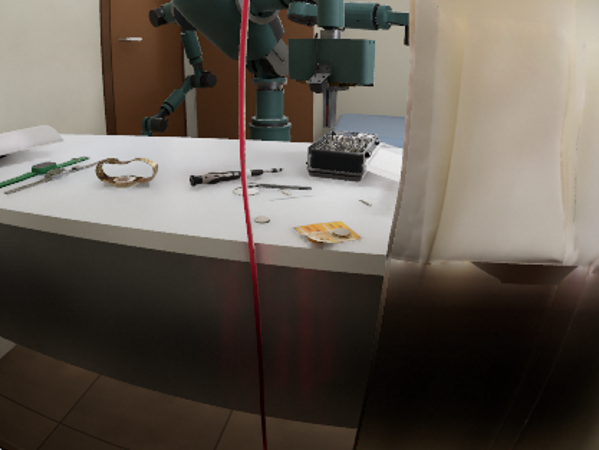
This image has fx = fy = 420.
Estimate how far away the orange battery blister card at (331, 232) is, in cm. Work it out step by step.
Real size ≈ 6.4 cm
Endpoints: (299, 232), (354, 232)
Apparent size = 354 − 299 = 55 px
Depth = focal length × real size / apparent size = 420 × 6.4 / 55 = 48.9 cm
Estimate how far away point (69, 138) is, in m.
1.025
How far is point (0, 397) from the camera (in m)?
1.023
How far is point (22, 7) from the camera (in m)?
1.275
